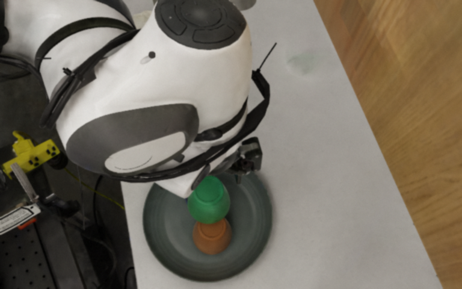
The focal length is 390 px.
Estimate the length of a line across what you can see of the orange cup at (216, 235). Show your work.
Real span ≈ 7.5 cm
Endpoints: (193, 239), (232, 234)
Span in pixels = √((232 − 193)² + (239 − 234)²) = 39 px
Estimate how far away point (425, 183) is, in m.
0.256
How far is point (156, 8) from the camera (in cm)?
28.8
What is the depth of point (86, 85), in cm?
29.4
